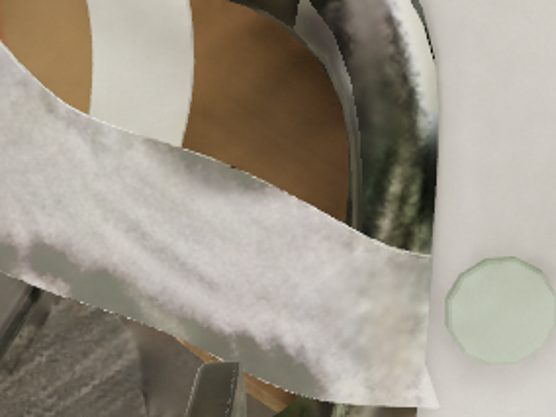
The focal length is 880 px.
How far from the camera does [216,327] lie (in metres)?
0.182

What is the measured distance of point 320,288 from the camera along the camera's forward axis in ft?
0.605

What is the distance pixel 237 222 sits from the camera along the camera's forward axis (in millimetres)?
181

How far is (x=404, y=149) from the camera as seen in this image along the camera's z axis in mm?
201

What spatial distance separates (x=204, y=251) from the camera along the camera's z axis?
18.2cm

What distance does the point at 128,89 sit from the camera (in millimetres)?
225

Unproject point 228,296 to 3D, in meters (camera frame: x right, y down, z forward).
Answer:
(-0.010, 0.018, 0.182)

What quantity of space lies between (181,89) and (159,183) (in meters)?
0.042

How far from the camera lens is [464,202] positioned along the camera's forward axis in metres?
0.194

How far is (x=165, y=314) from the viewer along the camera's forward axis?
184 mm

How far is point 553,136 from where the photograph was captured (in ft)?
0.629

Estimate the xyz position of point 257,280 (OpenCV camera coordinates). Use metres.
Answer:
(-0.004, 0.015, 0.181)

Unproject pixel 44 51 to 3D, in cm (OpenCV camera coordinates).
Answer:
(-7.2, -4.8, 28.5)
